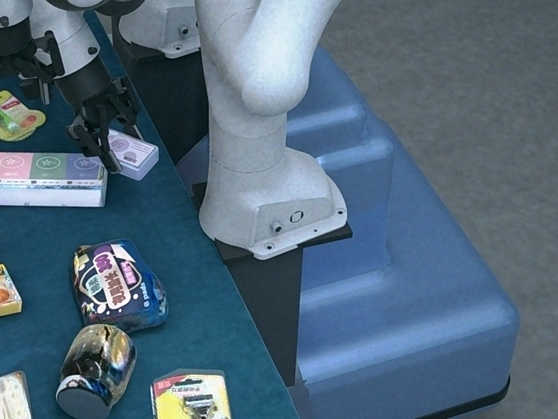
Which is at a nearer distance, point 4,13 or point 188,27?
point 4,13

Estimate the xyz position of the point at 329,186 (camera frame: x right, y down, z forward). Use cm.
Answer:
(7.6, -3.5, 217.5)

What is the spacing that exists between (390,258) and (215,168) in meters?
0.636

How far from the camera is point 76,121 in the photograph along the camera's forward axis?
6.754 feet

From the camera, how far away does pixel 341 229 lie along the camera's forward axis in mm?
2184

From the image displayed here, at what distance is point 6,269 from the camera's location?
6.933ft

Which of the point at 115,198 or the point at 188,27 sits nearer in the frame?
the point at 115,198

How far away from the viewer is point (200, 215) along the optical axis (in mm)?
2194

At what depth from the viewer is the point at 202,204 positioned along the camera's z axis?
7.209ft

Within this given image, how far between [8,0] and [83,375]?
1.605ft

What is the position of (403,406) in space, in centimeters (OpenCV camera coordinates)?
(22.3, 35.3, 260.0)

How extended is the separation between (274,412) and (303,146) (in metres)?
0.562

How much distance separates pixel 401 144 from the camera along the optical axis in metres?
2.904

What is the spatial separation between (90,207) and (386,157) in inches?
20.43

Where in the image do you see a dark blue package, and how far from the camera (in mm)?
(110, 296), 2031 mm

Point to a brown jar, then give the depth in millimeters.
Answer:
[98, 348], 1895 millimeters

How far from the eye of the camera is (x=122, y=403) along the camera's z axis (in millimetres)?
1942

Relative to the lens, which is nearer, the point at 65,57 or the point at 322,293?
the point at 65,57

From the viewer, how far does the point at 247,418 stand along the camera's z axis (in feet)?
6.334
